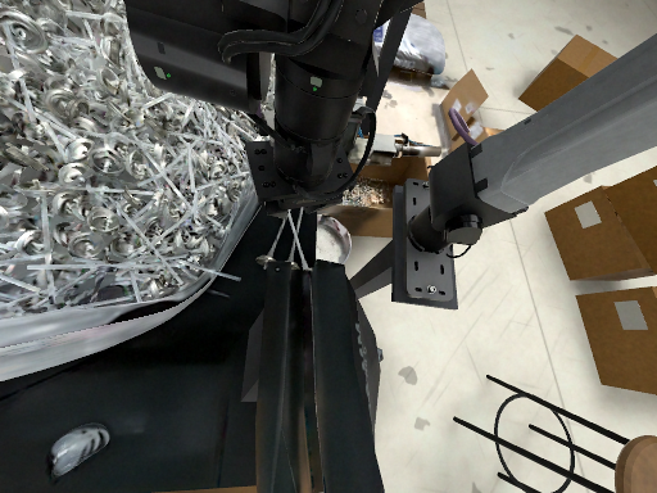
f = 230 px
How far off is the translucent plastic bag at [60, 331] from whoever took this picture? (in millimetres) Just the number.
206

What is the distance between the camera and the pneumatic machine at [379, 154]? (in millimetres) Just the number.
563

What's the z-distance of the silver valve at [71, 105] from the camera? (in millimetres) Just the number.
243

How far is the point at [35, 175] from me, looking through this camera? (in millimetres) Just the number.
253

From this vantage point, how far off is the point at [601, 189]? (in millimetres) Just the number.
1303

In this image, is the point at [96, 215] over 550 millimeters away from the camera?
no

